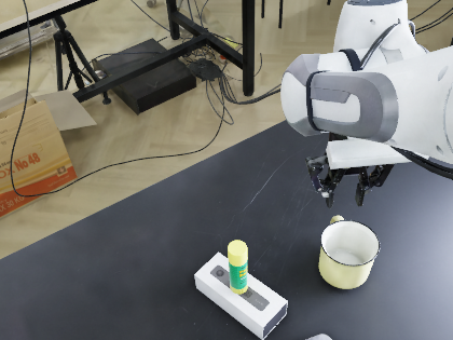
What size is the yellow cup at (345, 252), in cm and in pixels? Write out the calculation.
Actual span ≈ 12.0 cm
Edge pixels: (330, 284), (360, 222)
Span in pixels = √((360 − 330)² + (284 − 222)²) = 69 px
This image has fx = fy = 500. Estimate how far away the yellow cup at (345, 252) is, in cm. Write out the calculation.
Distance = focal length × actual span ÷ span in pixels = 500 × 12.0 ÷ 69 = 87.0 cm
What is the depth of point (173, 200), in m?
1.06
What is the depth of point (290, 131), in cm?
115.5
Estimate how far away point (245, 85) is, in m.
2.36
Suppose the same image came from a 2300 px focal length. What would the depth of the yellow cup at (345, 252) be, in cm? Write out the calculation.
Distance = focal length × actual span ÷ span in pixels = 2300 × 12.0 ÷ 69 = 400.0 cm
